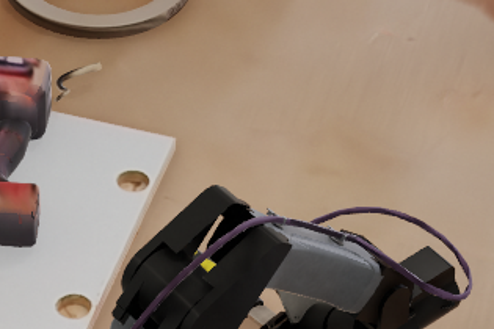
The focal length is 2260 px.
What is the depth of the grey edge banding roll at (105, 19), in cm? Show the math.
True span ≈ 17.0 cm
Endpoints: (26, 19), (169, 19)
Span in the image = 169 - 26 = 143 px
Depth = focal length × true span / span in the image = 2260 × 17.0 / 143 = 268.7 cm
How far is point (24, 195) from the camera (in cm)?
236.5
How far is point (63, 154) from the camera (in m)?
2.503
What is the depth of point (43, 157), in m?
2.498
